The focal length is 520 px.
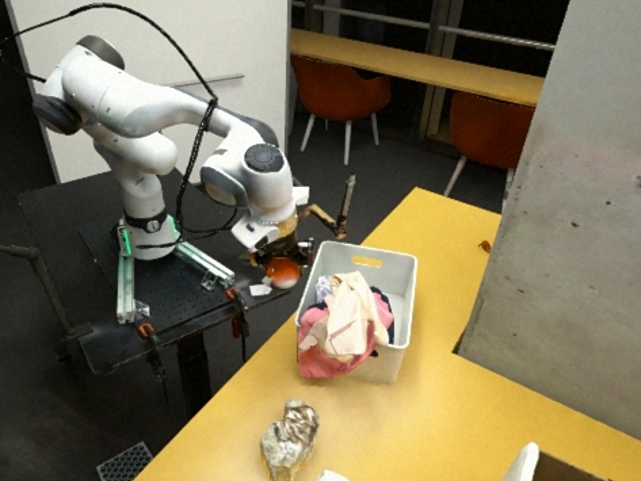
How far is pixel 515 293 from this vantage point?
51.16 inches

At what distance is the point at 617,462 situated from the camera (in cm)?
126.6

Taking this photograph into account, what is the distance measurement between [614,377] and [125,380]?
1.848 metres

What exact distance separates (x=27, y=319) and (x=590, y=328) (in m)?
2.419

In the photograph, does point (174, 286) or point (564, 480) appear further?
point (174, 286)

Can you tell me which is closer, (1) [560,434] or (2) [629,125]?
(2) [629,125]

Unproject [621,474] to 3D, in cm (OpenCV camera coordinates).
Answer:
(68.6, 53.8, 124.1)

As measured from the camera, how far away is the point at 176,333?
1.374 m

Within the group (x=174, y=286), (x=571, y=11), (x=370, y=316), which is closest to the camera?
(x=571, y=11)

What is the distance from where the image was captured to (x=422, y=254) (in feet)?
6.116

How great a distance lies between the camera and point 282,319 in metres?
2.598

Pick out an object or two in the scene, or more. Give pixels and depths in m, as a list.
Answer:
- cream cloth [344, 335]: 1.184 m

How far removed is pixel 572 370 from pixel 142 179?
48.12 inches

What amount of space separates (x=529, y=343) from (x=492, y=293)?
161 millimetres

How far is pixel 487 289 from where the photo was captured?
1.336 meters

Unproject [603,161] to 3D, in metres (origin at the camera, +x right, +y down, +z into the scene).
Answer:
(0.547, -0.152, 1.051)

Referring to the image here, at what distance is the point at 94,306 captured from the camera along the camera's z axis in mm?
1437

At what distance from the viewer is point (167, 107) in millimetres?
961
